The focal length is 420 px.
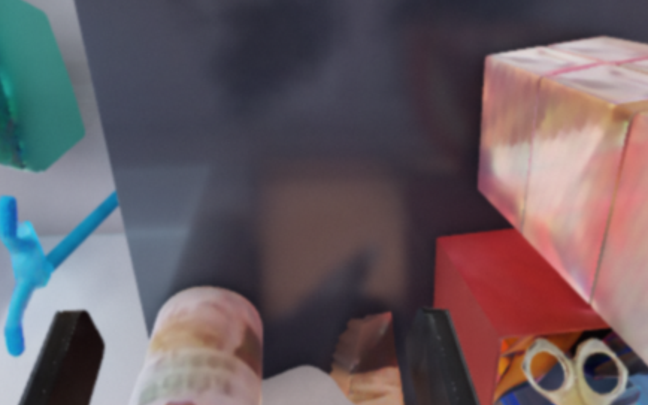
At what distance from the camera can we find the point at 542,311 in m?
0.294

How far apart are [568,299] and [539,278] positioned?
0.075 feet

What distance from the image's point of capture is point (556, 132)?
0.238 m

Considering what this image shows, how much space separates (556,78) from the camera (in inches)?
9.31

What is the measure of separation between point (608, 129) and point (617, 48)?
0.104 m

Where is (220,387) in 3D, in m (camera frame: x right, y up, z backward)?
(-0.074, -0.125, -0.286)

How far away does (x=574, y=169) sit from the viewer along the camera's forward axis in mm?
230

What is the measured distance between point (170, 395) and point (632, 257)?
0.863ft

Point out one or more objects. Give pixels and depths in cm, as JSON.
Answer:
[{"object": "yellow lid canister", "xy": [182, 372], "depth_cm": 28.7}]

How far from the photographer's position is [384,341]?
404 mm

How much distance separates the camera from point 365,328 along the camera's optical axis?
38.7cm

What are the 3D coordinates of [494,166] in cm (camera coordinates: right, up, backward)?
(11.5, 2.7, -31.4)

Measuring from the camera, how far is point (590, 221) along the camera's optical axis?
22.5 cm

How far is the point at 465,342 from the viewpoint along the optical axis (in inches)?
13.36
